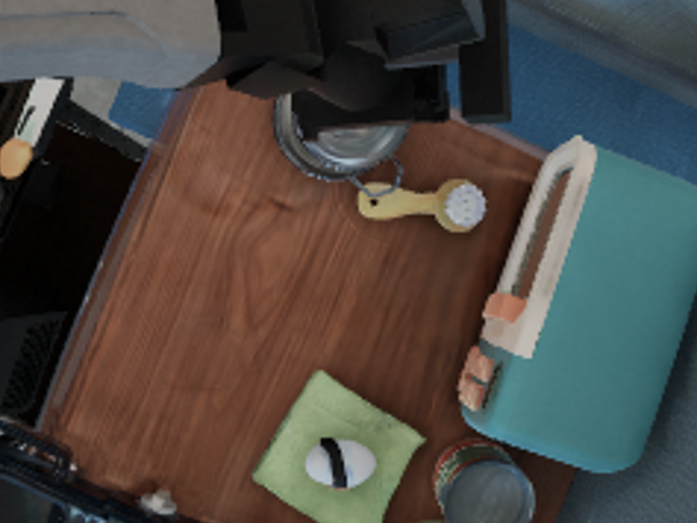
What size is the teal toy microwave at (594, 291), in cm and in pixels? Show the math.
True size: about 20.6 cm
Edge pixels: (538, 452), (640, 162)
Size in the image = sqrt((640 - 538)^2 + (452 - 162)^2) = 307 px
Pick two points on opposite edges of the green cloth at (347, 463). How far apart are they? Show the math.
True size: about 10.5 cm
Edge pixels: (282, 423), (393, 491)
Size in the image = sqrt((393 - 282)^2 + (491 - 423)^2) = 130 px
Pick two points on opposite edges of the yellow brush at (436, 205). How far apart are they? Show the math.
True size: about 10.0 cm
Edge pixels: (358, 205), (485, 205)
Size in the image = 485 - 358 = 127 px
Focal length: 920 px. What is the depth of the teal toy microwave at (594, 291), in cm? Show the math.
Depth = focal length * true size / size in the image = 920 * 20.6 / 307 = 61.7 cm
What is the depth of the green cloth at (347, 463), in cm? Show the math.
Depth = focal length * true size / size in the image = 920 * 10.5 / 130 = 74.3 cm
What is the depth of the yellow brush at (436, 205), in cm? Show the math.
Depth = focal length * true size / size in the image = 920 * 10.0 / 127 = 72.4 cm
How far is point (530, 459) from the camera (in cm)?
73.8
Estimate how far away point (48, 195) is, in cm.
121.1
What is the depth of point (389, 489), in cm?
71.5
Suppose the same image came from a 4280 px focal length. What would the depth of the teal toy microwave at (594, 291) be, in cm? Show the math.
Depth = focal length * true size / size in the image = 4280 * 20.6 / 307 = 287.2 cm
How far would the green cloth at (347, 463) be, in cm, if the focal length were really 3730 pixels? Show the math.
Depth = focal length * true size / size in the image = 3730 * 10.5 / 130 = 301.3 cm
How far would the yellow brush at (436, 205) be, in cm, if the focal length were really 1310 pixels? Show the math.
Depth = focal length * true size / size in the image = 1310 * 10.0 / 127 = 103.1 cm
